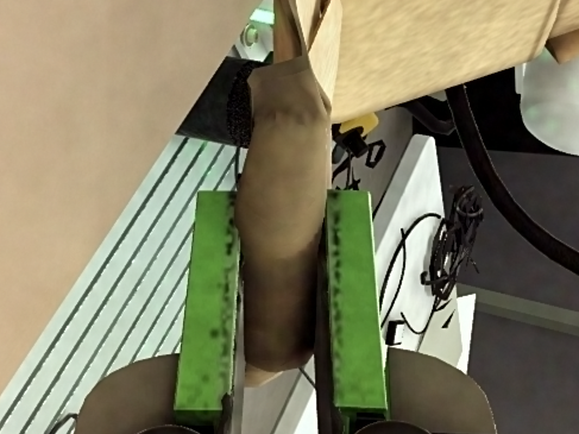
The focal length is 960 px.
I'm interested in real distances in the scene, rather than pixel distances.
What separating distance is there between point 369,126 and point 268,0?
0.274 metres

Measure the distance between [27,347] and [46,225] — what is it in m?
0.071

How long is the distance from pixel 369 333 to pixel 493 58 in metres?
0.186

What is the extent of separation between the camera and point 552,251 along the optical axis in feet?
3.145

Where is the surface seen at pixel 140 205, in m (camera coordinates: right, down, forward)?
(-0.136, -0.011, 0.875)

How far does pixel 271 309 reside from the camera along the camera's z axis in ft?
0.412

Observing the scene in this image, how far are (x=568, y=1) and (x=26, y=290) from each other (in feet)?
1.183

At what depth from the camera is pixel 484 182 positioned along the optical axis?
3.200 ft

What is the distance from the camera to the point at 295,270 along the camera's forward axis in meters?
0.125

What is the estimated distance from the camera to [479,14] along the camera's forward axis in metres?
0.254

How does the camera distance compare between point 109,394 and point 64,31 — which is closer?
point 109,394

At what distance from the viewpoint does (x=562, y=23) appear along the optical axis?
0.953 feet

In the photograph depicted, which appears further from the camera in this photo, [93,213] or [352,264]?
[93,213]

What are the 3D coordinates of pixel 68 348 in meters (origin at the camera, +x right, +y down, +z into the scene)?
(-0.189, 0.113, 0.821)

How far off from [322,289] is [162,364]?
22mm

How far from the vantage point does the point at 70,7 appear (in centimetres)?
51.6

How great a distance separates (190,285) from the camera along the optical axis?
11.9 cm

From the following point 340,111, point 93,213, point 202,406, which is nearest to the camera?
point 202,406

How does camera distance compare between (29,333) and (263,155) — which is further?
(29,333)

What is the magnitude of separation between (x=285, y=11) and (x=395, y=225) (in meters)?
1.160

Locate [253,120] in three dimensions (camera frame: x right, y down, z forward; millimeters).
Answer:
(-5, -13, 131)

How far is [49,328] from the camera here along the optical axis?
790 mm

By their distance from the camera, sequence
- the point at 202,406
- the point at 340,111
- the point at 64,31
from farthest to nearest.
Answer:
the point at 64,31, the point at 340,111, the point at 202,406
